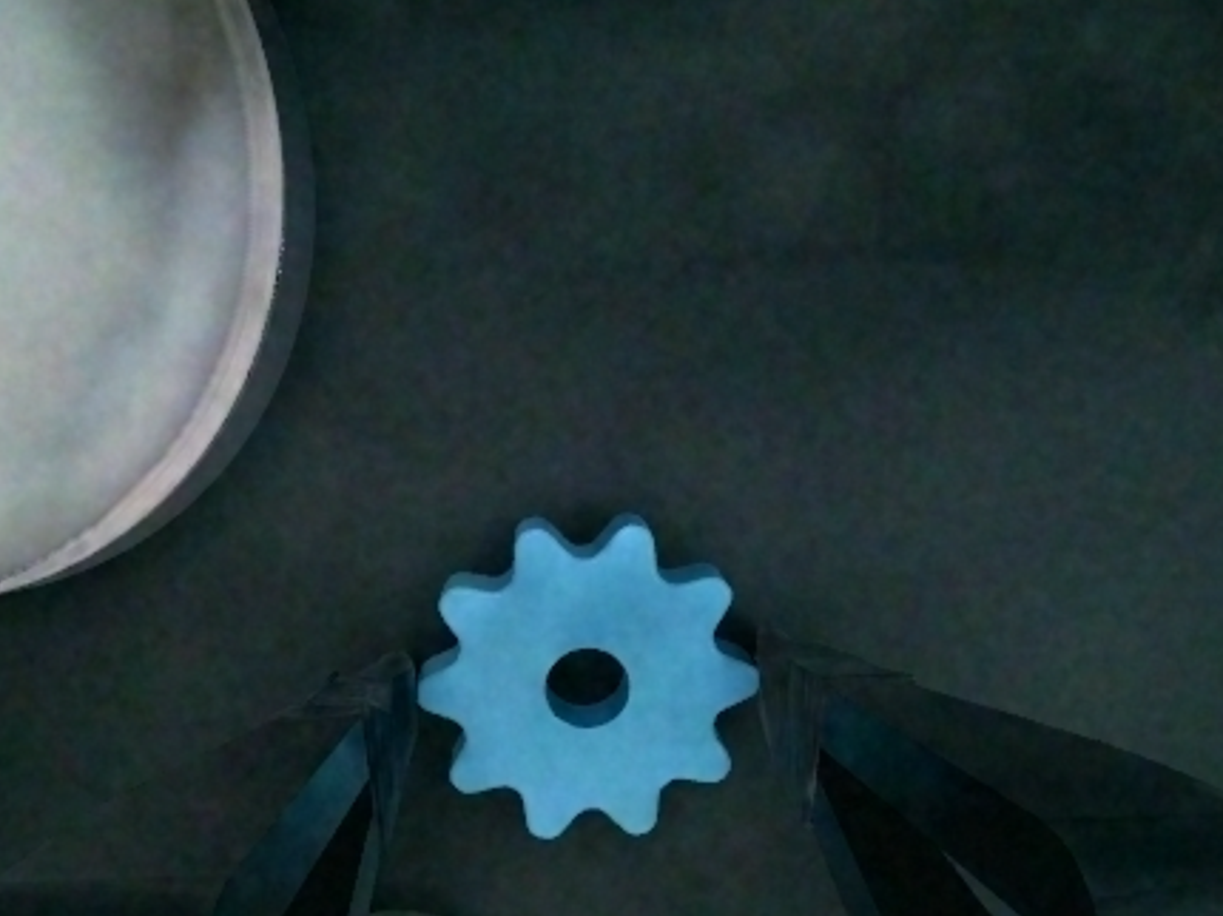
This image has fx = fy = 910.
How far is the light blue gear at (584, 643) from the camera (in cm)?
15.0
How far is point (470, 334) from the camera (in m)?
0.141
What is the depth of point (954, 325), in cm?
14.2
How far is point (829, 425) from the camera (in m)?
0.145
